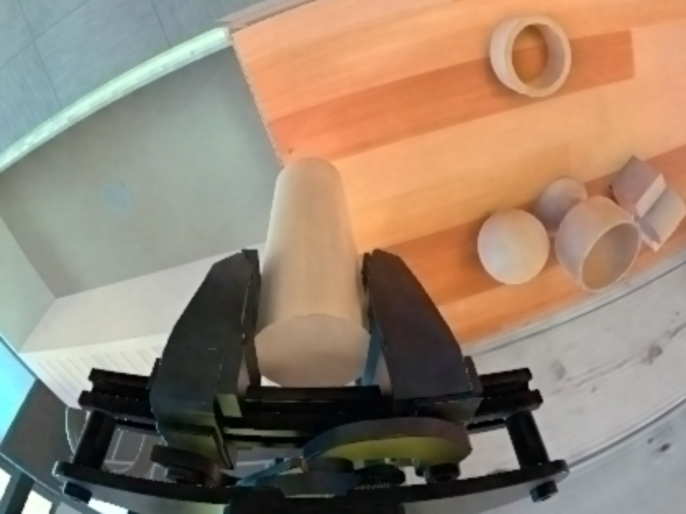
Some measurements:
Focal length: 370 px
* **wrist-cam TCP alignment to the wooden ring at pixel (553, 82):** Right 12.0 centimeters, up 5.1 centimeters.
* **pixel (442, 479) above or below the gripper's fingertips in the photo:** Below.
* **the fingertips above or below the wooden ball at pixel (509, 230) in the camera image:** Below.
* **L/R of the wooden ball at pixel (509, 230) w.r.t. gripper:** Right.
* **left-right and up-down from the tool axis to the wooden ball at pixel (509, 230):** Right 10.2 centimeters, down 2.4 centimeters.
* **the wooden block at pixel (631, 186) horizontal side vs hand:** Right.
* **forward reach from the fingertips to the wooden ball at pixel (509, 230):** 6.3 centimeters.
